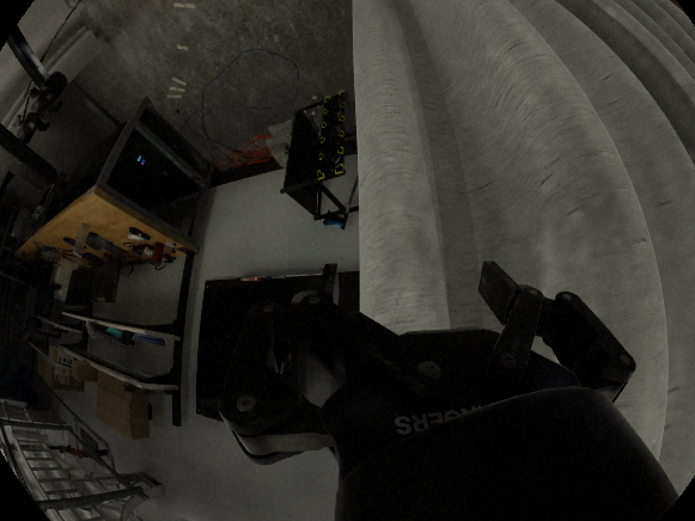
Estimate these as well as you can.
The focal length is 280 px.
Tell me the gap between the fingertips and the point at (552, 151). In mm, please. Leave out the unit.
169

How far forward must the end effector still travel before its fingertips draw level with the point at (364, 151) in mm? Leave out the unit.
124

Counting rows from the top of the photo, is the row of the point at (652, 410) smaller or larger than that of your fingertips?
Larger.

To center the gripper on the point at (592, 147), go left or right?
right

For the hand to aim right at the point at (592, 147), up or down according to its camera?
up

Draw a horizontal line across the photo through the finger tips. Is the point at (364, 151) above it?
Yes.

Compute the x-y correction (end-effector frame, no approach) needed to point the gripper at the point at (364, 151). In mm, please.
left by 23, then up by 66

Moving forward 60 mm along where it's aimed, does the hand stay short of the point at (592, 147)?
No.

